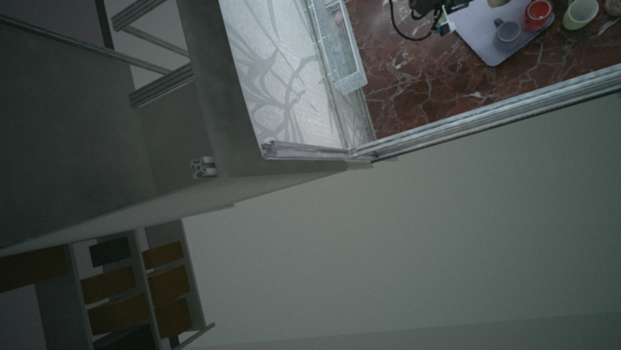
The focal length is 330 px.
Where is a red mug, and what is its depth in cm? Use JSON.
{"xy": [537, 17], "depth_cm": 116.1}
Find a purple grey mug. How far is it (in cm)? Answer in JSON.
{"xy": [501, 39], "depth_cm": 120.2}
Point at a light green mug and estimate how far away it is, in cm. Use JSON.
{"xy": [581, 10], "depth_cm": 115.9}
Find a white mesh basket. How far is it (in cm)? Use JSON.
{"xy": [324, 42], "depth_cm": 122.7}
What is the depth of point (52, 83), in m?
1.68
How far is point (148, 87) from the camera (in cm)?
200.6
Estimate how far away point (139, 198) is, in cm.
195.7
